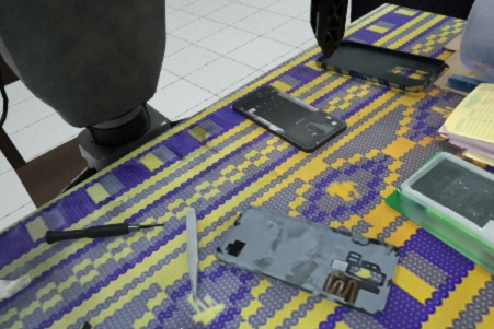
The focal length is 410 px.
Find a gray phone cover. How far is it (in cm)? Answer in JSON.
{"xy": [259, 247], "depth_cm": 40.1}
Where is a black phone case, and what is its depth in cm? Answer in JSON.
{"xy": [362, 60], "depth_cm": 63.6}
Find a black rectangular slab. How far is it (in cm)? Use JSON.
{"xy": [314, 130], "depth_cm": 51.4}
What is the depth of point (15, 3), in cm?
38.5
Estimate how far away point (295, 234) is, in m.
0.41
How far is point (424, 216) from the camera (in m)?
0.40
